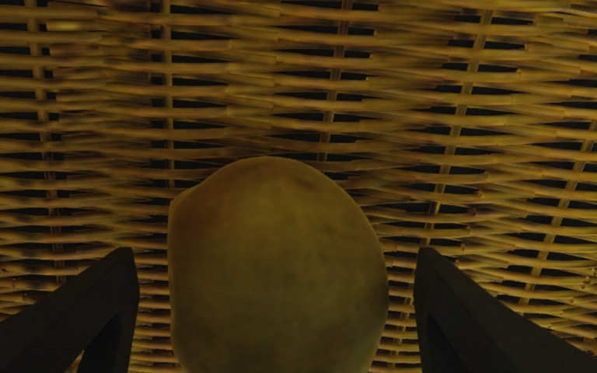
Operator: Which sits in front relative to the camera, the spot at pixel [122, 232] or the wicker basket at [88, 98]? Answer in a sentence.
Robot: In the depth comparison of the spot at pixel [122, 232] and the wicker basket at [88, 98], the closer one is the wicker basket at [88, 98].
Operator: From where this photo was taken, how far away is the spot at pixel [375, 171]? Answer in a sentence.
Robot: Seen from the camera, the spot at pixel [375, 171] lies at a depth of 159 mm.
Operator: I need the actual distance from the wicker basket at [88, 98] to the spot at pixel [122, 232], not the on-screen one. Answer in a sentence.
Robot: The actual distance between the wicker basket at [88, 98] and the spot at pixel [122, 232] is close to 39 mm.
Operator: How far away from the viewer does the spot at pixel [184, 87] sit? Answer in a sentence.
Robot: Measured from the camera, the spot at pixel [184, 87] is 142 mm away.
